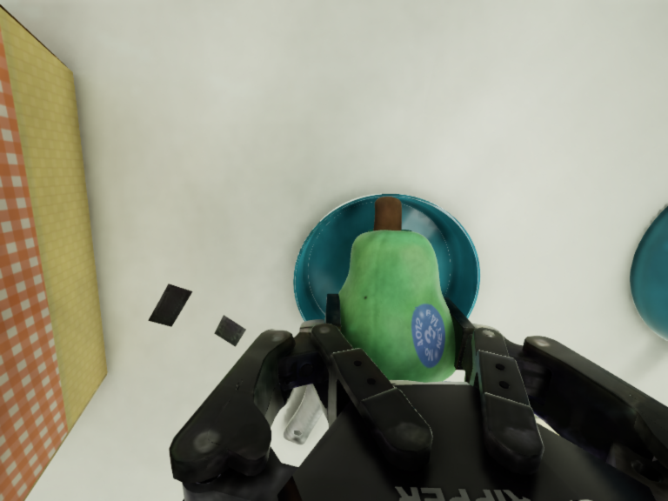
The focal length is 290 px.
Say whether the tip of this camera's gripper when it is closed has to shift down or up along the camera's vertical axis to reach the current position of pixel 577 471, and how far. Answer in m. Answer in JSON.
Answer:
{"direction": "down", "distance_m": 0.017}

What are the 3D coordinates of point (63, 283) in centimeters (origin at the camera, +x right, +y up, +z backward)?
(-16.8, -2.0, -18.3)

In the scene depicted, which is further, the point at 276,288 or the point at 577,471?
the point at 276,288

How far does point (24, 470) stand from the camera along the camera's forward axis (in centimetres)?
15.9

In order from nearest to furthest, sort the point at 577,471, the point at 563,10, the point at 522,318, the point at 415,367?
the point at 577,471
the point at 415,367
the point at 563,10
the point at 522,318

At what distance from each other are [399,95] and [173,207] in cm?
16.8

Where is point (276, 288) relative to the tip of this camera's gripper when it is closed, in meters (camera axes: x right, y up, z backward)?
(-0.072, 0.006, -0.046)

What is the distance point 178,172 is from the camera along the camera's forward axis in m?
0.20

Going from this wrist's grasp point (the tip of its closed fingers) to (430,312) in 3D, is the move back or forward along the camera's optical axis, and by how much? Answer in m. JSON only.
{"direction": "back", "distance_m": 0.040}

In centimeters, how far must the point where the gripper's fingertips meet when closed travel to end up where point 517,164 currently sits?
13.0

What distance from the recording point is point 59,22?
0.586 feet

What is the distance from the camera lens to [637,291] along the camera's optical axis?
0.674 ft

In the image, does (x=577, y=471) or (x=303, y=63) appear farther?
(x=303, y=63)

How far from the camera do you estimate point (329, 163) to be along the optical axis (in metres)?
0.20

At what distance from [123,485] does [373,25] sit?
16.51 inches

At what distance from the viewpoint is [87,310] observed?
0.682 ft

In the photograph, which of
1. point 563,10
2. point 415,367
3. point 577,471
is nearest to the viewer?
point 577,471

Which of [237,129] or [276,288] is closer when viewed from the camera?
[237,129]

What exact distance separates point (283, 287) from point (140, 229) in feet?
0.36

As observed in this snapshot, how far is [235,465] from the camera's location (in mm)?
67

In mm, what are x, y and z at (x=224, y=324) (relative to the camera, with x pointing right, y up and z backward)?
(-84, -57, -225)

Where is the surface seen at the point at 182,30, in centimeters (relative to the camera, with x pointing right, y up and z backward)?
(-9.2, 13.3, -17.8)

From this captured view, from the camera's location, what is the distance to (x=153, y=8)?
6.92 inches

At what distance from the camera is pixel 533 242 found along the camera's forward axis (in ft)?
0.67

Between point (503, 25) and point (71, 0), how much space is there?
0.26 metres

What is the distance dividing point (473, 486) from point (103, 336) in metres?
0.27

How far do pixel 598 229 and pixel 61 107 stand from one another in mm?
354
